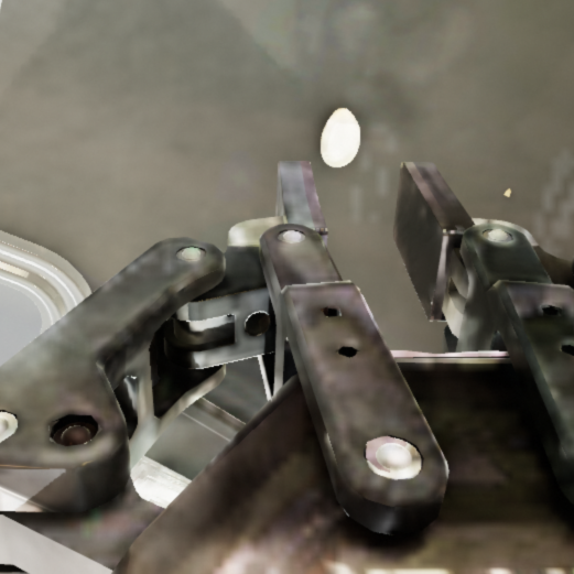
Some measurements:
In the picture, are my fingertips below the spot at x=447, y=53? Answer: Yes
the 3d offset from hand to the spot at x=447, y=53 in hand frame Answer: 0.034 meters right / 0.024 meters up / 0.048 meters forward
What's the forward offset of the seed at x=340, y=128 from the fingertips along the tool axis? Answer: 0.044 meters
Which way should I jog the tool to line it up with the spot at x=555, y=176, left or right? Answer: Right
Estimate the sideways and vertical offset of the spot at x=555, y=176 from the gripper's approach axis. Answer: 0.074 meters right / 0.015 meters down
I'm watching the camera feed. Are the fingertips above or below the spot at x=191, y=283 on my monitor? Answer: Above
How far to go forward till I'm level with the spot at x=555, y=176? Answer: 0.049 meters
